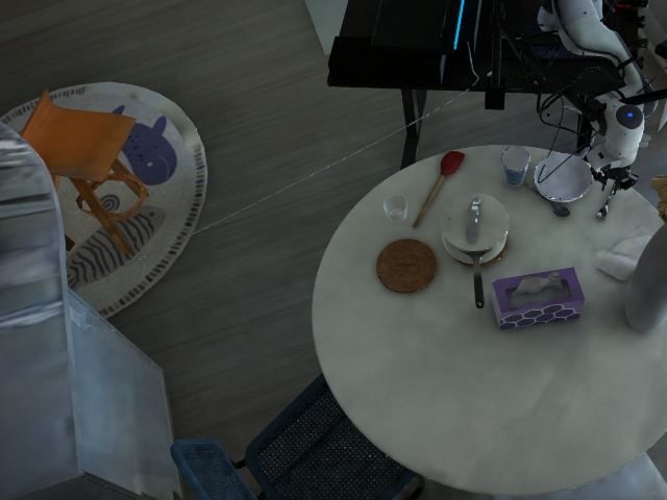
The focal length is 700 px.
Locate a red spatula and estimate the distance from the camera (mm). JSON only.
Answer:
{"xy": [448, 159], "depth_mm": 2354}

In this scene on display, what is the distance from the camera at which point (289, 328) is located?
3015 mm

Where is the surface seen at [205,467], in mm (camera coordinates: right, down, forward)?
(-364, 619, 1997)

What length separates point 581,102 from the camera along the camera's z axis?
6.382 feet

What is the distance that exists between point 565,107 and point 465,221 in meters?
1.535

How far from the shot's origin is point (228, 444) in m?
2.815

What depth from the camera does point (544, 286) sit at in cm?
198.9

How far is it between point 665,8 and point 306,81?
1734 mm

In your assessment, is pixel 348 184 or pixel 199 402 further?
pixel 348 184

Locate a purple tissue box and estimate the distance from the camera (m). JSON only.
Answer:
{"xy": [539, 290], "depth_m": 1.973}

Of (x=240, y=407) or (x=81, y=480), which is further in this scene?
(x=240, y=407)

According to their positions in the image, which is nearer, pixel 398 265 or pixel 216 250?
pixel 398 265

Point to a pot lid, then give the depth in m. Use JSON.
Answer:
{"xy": [488, 226], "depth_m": 2.076}

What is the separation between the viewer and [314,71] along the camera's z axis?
3.708 metres

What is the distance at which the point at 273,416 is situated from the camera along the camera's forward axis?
284.0 cm

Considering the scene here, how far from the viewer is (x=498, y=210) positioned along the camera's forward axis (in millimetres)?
2095

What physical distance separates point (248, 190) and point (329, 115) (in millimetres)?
573

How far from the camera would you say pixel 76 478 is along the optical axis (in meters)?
2.012

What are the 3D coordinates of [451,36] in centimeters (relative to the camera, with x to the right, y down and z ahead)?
(41.4, -74.5, 245.0)

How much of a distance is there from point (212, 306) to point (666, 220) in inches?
81.46

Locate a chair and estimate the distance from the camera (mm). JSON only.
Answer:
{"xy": [315, 394], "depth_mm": 2374}
